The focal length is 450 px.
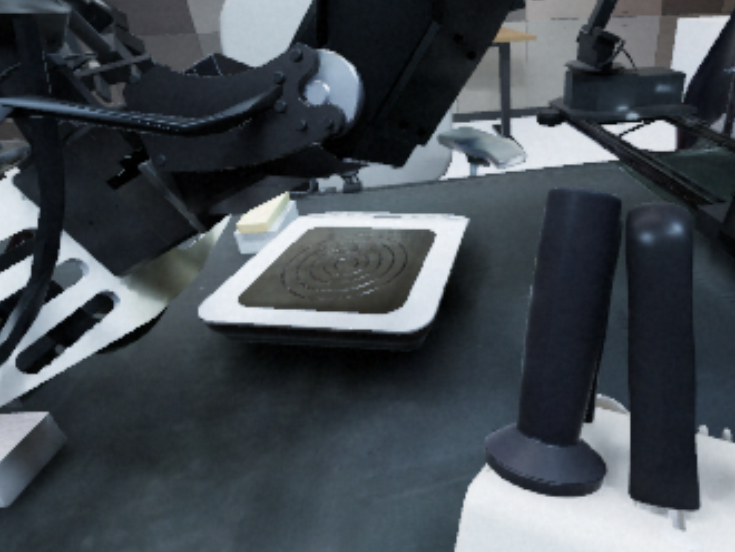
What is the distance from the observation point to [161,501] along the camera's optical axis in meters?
0.267

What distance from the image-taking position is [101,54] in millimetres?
749

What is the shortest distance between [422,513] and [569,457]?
162mm

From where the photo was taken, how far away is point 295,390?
308 mm

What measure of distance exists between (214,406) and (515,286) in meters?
0.212

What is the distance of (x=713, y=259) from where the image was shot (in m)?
0.318

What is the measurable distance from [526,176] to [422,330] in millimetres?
334

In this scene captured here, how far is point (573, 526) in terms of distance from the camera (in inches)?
2.75

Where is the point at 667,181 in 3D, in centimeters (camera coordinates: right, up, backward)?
(35.0, 10.9, -43.8)

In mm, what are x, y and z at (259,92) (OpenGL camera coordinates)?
(-27, 56, -145)

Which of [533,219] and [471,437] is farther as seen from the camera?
[533,219]

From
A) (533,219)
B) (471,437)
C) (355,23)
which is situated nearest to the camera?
(355,23)

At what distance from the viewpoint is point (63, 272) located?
0.498m

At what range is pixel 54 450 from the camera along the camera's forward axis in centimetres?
30.9

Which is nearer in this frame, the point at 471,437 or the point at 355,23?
the point at 355,23

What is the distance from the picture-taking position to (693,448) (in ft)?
0.220

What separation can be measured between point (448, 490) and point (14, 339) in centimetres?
17.1
